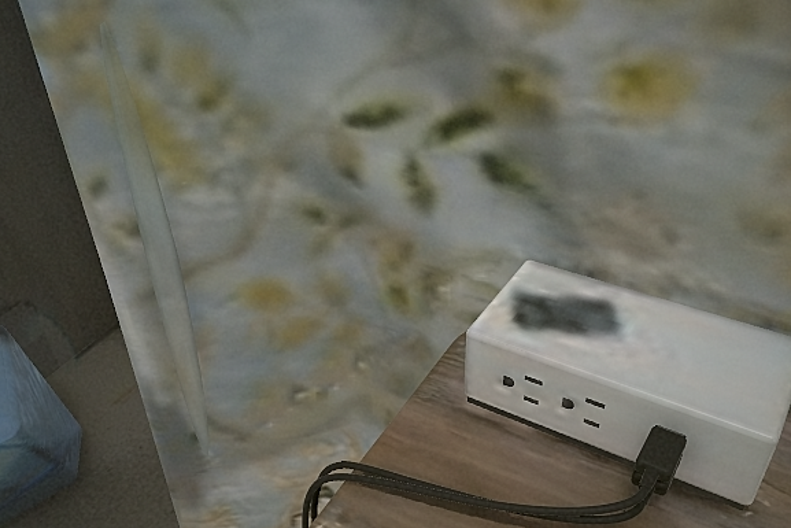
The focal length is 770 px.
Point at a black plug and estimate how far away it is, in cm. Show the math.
Pixel: (658, 464)
Endpoints: (640, 452), (675, 467)
Apparent size = √((675 − 640)² + (467 − 452)²) = 38 px
True size ≈ 1.5 cm
Distance = focal length × true size ÷ apparent size = 770 × 1.5 ÷ 38 = 30.4 cm
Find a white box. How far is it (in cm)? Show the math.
Pixel: (635, 368)
Endpoints: (483, 311), (782, 429)
Apparent size = √((782 − 483)² + (429 − 311)²) = 321 px
True size ≈ 13.7 cm
Distance = focal length × true size ÷ apparent size = 770 × 13.7 ÷ 321 = 32.9 cm
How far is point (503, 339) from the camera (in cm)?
35.8
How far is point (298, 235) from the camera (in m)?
0.48
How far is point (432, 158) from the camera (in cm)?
39.2
